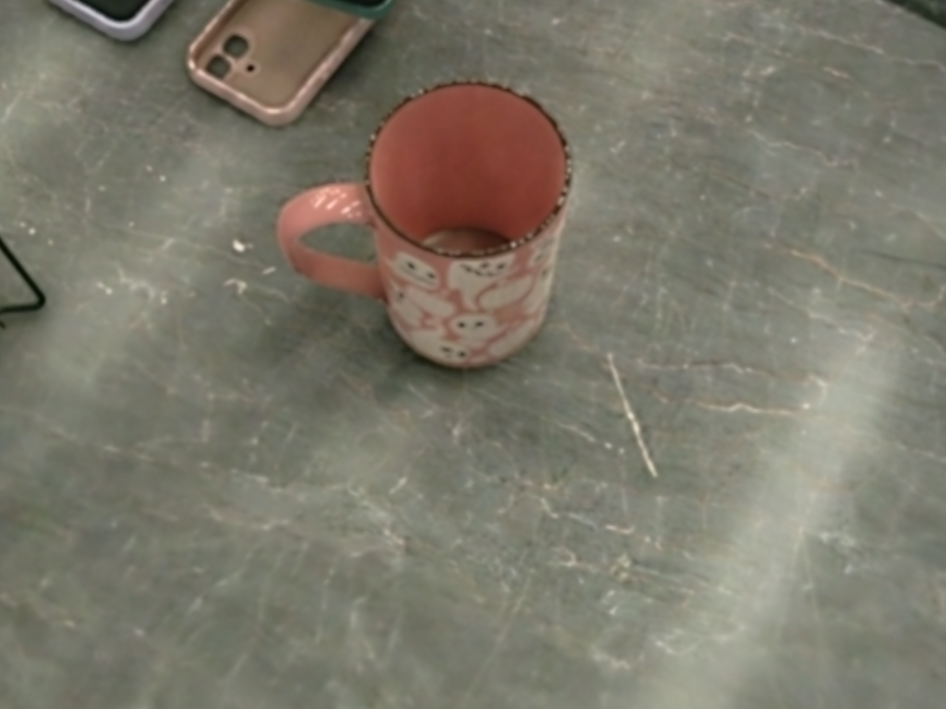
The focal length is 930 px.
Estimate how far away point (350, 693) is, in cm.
43.8
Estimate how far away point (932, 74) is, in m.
0.539
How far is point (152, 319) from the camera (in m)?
0.501
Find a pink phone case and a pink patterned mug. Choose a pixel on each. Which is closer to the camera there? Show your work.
Pink phone case: at (317, 43), depth ≈ 55.1 cm
Pink patterned mug: at (467, 167), depth ≈ 45.8 cm
Depths: 45.8 < 55.1
Closer: pink patterned mug
